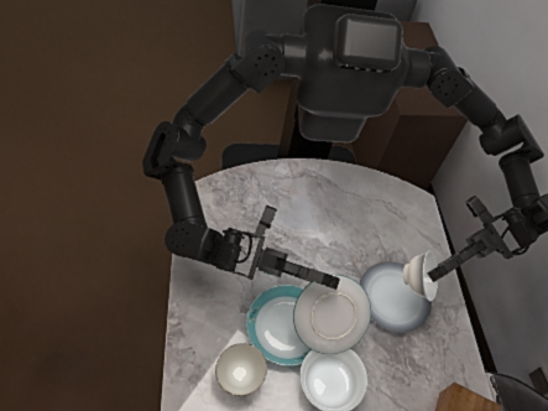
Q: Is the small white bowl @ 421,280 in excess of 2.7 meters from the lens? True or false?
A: False
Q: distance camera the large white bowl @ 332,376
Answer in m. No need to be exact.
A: 1.3
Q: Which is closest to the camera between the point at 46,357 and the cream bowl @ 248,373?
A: cream bowl @ 248,373
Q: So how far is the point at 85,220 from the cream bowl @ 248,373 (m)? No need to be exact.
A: 1.3
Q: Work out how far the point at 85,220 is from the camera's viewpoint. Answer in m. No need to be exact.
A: 2.3
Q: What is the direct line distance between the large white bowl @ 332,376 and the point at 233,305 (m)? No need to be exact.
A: 0.3
